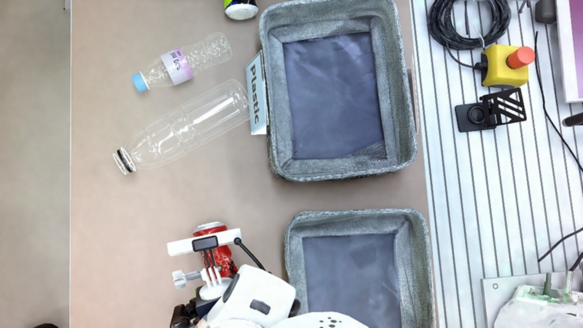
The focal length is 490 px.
- From the camera, how far is the clear plastic bottle near column 191, row 119? (in inches) Round it. Answer in JSON.
- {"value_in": 30}
- From the camera, how far is the cable coil near column 456, row 41? (in inches) Round it. Answer in JSON.
- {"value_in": 40}
- From the camera, how far is the phone stand near column 479, row 116? (in inches) Round it. Answer in JSON.
- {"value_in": 40}
- From the camera, how far is point column 557, row 20? (in inches) Round it. Answer in JSON.
- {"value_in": 40}
- From the camera, how far is the grey fabric basket near column 323, row 126? (in inches) Round it. Answer in JSON.
- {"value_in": 33}
- From the camera, how far is the emergency stop button near column 504, row 64? (in inches) Round it. Answer in JSON.
- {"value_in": 39}
